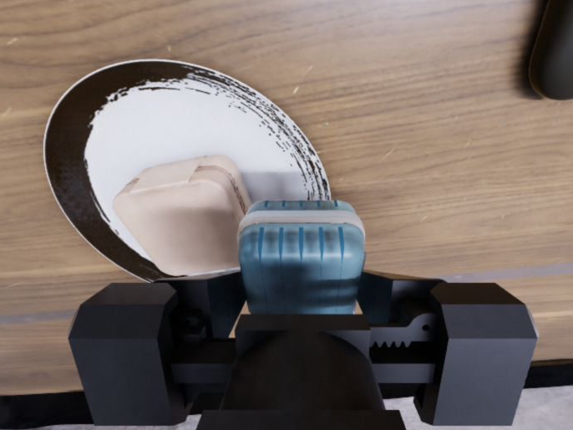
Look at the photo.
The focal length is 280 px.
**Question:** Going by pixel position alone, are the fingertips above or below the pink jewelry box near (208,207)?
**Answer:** Below.

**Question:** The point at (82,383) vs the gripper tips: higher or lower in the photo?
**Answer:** Lower.

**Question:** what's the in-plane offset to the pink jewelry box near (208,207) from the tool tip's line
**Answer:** Left by 3.0 inches / up by 1.7 inches.

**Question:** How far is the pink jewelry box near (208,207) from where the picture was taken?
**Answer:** Approximately 8.8 inches.

